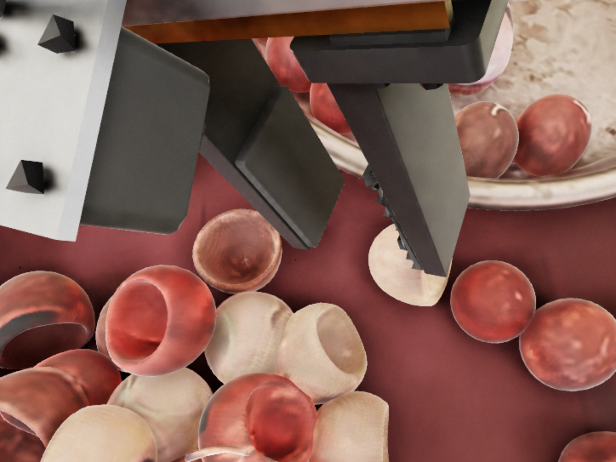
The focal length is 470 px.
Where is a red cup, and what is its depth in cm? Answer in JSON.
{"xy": [168, 326], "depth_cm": 12.9}
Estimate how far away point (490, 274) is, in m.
0.164
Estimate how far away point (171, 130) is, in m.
0.061
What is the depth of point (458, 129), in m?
0.185
